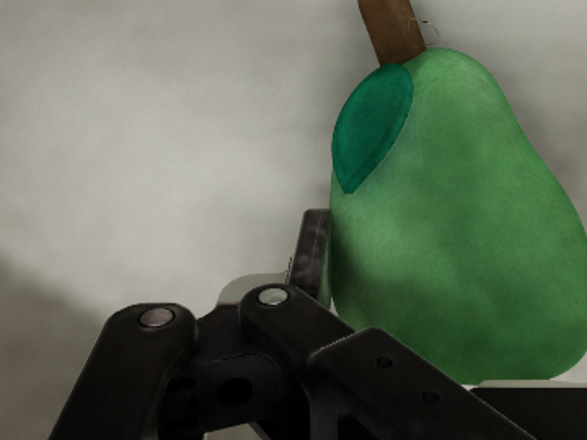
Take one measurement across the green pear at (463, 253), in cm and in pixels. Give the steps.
Real size: about 7.3 cm
Edges: (460, 52), (466, 384)
Apparent size = sqrt((466 - 460)^2 + (384 - 52)^2) = 332 px
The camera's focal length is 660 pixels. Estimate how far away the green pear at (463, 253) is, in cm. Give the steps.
Depth = focal length * real size / apparent size = 660 * 7.3 / 332 = 14.5 cm
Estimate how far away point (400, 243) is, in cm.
14.1
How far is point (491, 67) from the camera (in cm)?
17.2
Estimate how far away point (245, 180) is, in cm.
18.2
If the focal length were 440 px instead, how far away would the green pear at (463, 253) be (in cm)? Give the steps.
Depth = focal length * real size / apparent size = 440 * 7.3 / 332 = 9.7 cm
